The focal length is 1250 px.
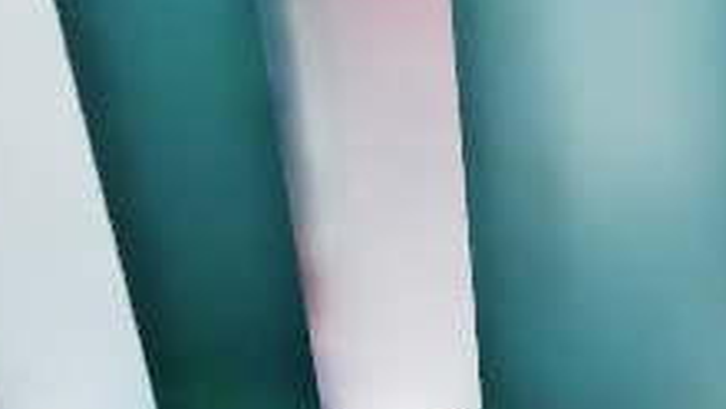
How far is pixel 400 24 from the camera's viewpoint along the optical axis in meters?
0.127

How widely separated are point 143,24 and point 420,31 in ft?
0.091

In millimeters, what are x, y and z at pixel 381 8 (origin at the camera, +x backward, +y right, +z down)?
(-126, 2, -20)

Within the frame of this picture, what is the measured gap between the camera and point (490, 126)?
0.447 feet

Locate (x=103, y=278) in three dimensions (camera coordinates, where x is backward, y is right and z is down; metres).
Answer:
(-0.140, -0.028, 0.008)

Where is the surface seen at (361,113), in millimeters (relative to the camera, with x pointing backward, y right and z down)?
(-132, 0, -9)

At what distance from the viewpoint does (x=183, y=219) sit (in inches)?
5.55

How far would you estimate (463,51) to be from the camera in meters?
0.132

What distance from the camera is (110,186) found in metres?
0.139

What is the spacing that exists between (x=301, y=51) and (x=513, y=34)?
0.022 metres

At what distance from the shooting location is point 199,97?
0.134 metres

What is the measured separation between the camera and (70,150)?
0.133 m

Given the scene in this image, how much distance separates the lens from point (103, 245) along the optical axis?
5.45 inches

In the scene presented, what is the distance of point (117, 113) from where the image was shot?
13.5cm
